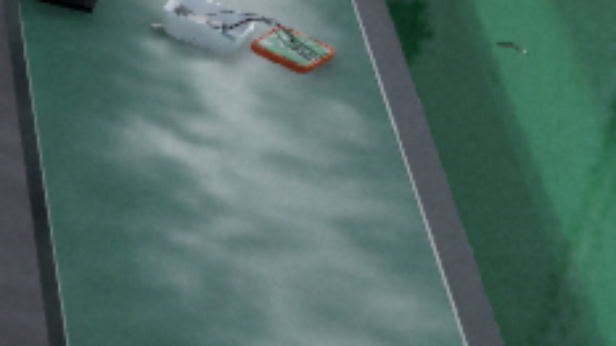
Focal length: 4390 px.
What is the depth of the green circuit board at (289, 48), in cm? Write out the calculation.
Physical span: about 6.4 cm
Opposite edges: (262, 36), (322, 63)
Apparent span = sqrt((322 - 262)^2 + (63 - 36)^2) = 66 px
Distance = focal length * physical span / apparent span = 4390 * 6.4 / 66 = 425.7 cm
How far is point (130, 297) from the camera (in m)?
3.53
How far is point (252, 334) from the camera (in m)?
3.53
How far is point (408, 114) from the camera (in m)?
4.10
